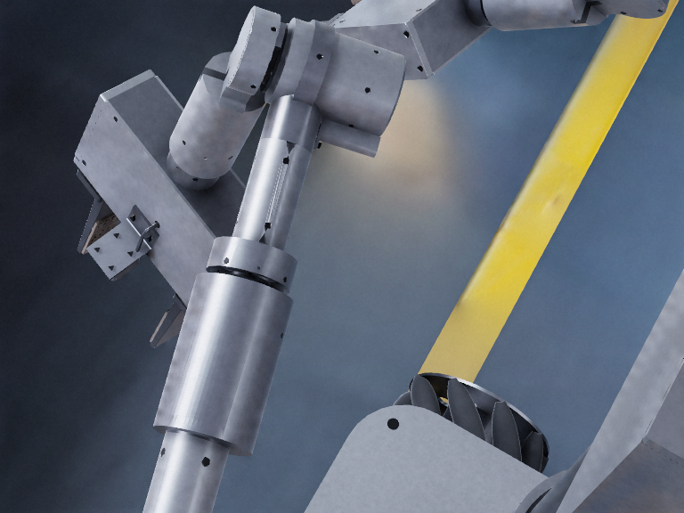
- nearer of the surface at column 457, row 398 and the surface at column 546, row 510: The surface at column 546, row 510.
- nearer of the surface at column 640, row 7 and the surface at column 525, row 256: The surface at column 640, row 7.
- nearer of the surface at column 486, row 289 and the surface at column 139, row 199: The surface at column 139, row 199.
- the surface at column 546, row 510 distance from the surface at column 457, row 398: 0.82 m.
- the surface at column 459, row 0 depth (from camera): 1.48 m.
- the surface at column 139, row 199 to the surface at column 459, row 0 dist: 0.27 m.
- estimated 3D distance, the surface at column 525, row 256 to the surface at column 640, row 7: 1.20 m.
